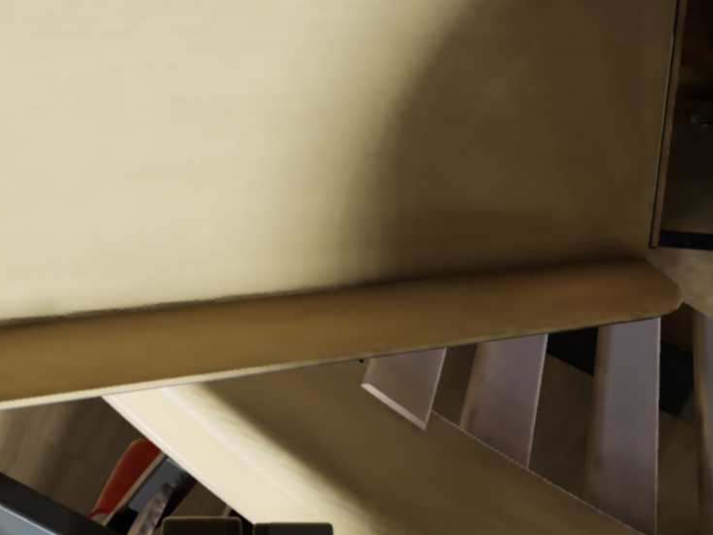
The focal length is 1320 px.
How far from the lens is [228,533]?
0.363ft

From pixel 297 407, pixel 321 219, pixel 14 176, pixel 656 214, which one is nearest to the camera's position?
pixel 14 176

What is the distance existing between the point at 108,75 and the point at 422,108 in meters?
0.067

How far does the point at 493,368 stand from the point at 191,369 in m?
0.243

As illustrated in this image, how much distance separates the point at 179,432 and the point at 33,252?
0.395 feet

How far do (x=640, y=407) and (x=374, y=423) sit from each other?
143 millimetres

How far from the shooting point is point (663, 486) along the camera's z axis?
1349mm

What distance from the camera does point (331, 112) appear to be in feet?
0.897

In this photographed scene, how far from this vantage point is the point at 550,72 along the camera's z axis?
11.29 inches

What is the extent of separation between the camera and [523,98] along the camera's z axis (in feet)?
0.941

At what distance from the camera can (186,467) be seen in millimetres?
377

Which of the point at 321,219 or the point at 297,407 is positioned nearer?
the point at 321,219

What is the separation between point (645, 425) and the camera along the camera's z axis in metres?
0.501

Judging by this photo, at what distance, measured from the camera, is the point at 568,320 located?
0.278m

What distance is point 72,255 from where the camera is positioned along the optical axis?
26.6cm

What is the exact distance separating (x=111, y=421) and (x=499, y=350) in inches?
38.62

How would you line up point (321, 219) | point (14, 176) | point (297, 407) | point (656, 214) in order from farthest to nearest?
point (297, 407), point (656, 214), point (321, 219), point (14, 176)

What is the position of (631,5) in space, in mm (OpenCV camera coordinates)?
(59, -56, 287)

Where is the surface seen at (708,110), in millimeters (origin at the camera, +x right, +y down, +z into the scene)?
(106, -48, 408)

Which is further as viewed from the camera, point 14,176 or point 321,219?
point 321,219

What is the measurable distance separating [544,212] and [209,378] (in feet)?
0.300

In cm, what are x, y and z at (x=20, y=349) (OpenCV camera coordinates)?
(-6.6, 1.6, 25.7)
